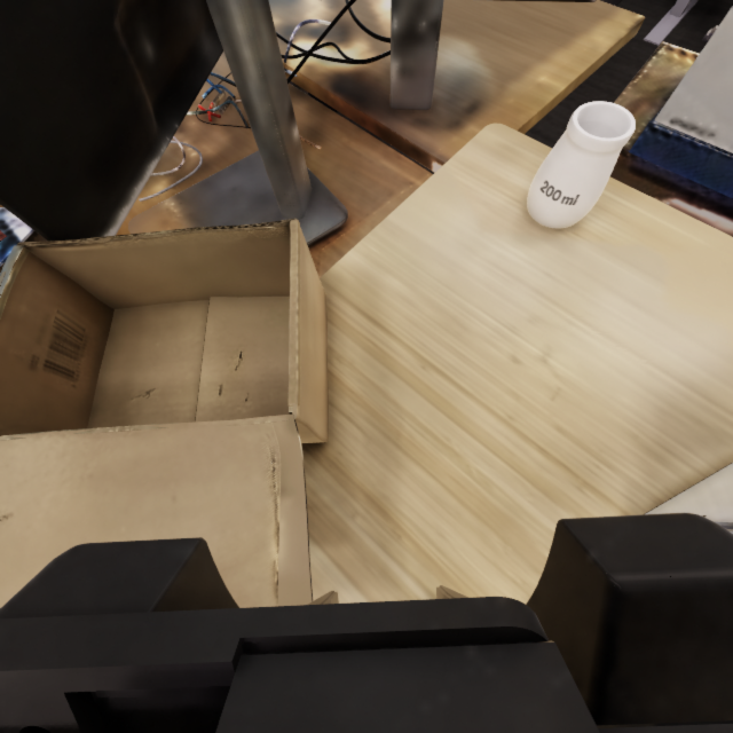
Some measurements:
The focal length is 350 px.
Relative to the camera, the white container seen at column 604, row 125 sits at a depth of 32.7 centimetres.
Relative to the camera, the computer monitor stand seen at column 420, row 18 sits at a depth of 45.3 centimetres.
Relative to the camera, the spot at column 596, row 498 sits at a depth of 28.7 centimetres.
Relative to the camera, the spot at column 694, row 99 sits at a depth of 50.0 centimetres.
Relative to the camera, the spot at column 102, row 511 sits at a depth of 21.0 centimetres.
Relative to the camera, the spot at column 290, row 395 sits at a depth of 22.0 centimetres.
